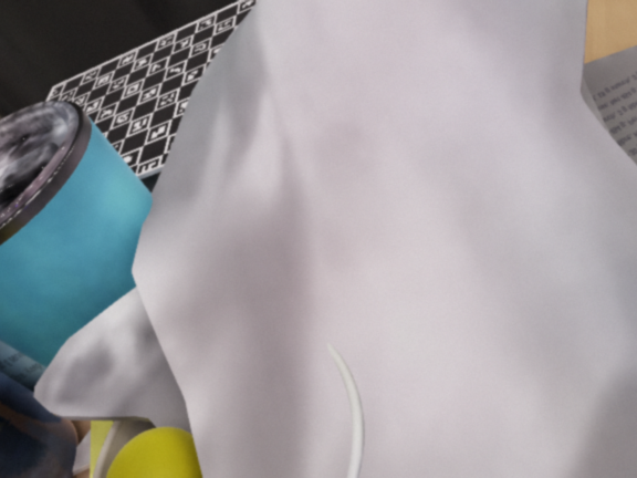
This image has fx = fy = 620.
Prompt: What's the camera's distance to the spot at pixel [163, 315]?
Response: 19.6 cm

Prompt: Which is further off, the spot at pixel [348, 331] or the spot at pixel [23, 178]?
Response: The spot at pixel [23, 178]

Prompt: Give the depth of the spot at pixel [194, 132] relative to the camera.
Response: 30.2 cm

Prompt: Need the farther of the spot at pixel [278, 17] and the spot at pixel [117, 236] from the camera.
Response: The spot at pixel [278, 17]

Prompt: What's the z-distance of the spot at pixel [136, 34] from the camera?
Response: 78.3 cm

